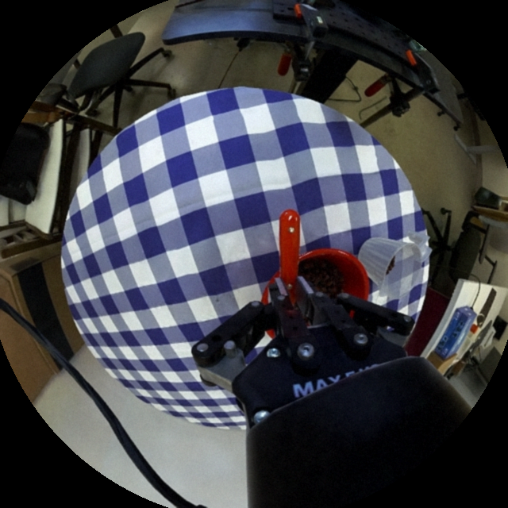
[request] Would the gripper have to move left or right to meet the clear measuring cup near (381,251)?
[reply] Right, no doubt.
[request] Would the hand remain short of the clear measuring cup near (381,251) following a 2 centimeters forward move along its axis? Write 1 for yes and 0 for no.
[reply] 1
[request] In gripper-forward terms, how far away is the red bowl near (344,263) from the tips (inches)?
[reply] Looks like 2.9 inches.
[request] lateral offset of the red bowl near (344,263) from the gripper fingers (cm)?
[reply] Should be 10.1 centimeters to the right.
